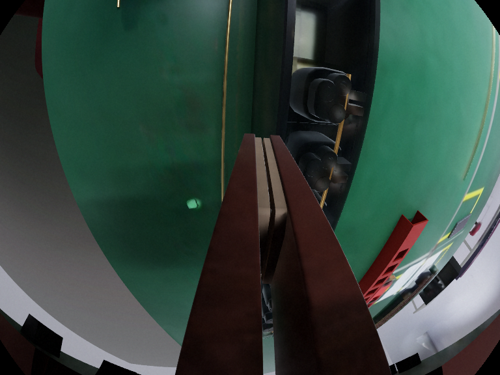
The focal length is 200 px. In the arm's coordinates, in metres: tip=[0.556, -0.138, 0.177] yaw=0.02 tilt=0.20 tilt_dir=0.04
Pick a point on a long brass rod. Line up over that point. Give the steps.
Long brass rod: pixel (223, 127)
Spot straight below the gripper: (232, 115)
Offset right in the picture ≈ -0.007 m
Offset up in the picture ≈ -0.009 m
Picture right, in the arm's axes = (cos(yaw), sin(yaw)) = (cos(0.02), sin(0.02)) = (1.000, 0.020)
Picture up, in the arm's axes = (-sin(yaw), cos(yaw)) = (-0.020, 1.000)
Move = offset right × picture right + offset up × picture up = -0.007 × (1.000, 0.020) + (-0.009) × (-0.020, 1.000) = (-0.007, -0.009) m
Target = tip + move = (0.556, -0.138) + (-0.007, -0.009) = (0.549, -0.147) m
Distance to move = √((-0.007)² + (-0.009)²) = 0.011 m
Already lined up (within 0.02 m)? 0.011 < 0.02, so yes
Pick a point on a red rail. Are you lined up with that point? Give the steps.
Red rail: pixel (393, 253)
Spot straight below the gripper: (232, 115)
Offset right in the picture ≈ 0.281 m
Offset up in the picture ≈ -0.203 m
Picture right, in the arm's axes = (cos(yaw), sin(yaw)) = (cos(0.02), sin(0.02)) = (1.000, 0.020)
Picture up, in the arm's axes = (-sin(yaw), cos(yaw)) = (-0.020, 1.000)
Move = offset right × picture right + offset up × picture up = 0.281 × (1.000, 0.020) + (-0.203) × (-0.020, 1.000) = (0.285, -0.197) m
Target = tip + move = (0.556, -0.138) + (0.285, -0.197) = (0.841, -0.335) m
Distance to move = √(0.285² + (-0.197)²) = 0.346 m
Lined up (within 0.02 m)? 0.346 ≥ 0.02, so no
